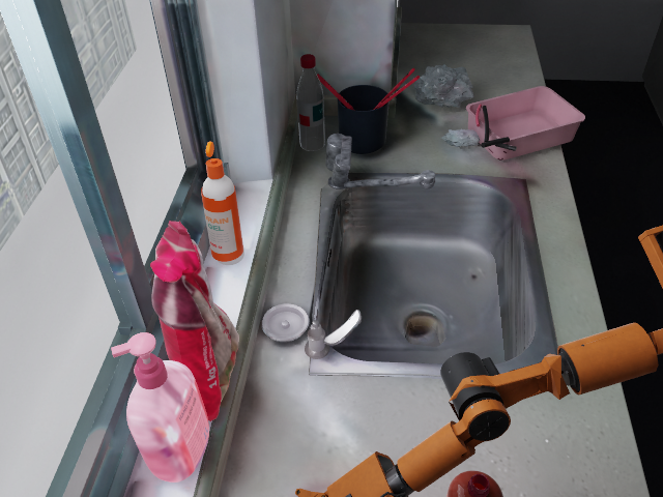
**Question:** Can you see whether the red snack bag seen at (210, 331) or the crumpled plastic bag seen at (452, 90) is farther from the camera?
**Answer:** the crumpled plastic bag

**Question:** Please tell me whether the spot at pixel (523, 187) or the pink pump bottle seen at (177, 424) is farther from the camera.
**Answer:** the spot at pixel (523, 187)

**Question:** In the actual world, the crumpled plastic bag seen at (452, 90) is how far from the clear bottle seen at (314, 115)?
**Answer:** 0.37 meters

